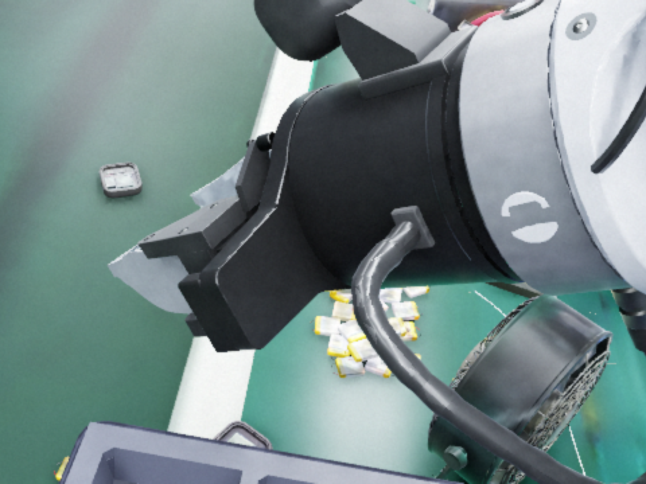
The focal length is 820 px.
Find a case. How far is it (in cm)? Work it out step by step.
Position in the image: (115, 175)
Edges: (101, 182), (141, 177)
Size in the image = √((141 - 101)² + (182 - 177)²) = 40 px
True size ≈ 3.7 cm
Depth = focal length · true size / size in the image = 820 · 3.7 / 40 = 75.8 cm
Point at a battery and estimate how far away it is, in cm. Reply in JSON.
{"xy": [325, 323], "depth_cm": 61.7}
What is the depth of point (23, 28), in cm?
98.4
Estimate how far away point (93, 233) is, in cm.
70.8
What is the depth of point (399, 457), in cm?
53.6
